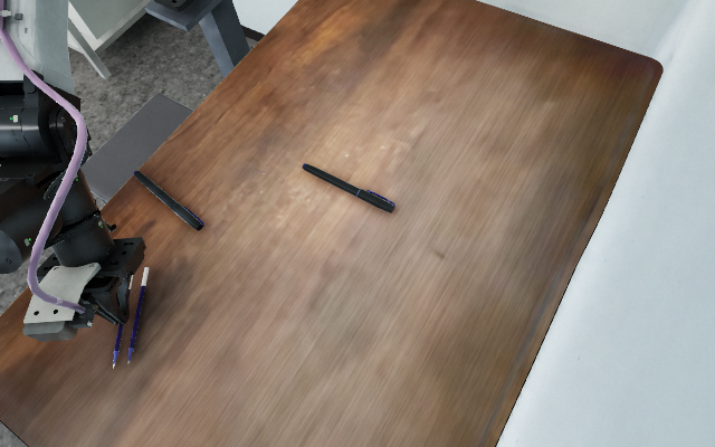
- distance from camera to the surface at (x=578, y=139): 26 inches
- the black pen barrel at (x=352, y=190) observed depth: 25 inches
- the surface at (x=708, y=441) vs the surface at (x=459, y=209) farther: The surface at (x=459, y=209)
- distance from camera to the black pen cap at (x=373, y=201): 25 inches
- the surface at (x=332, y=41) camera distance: 31 inches
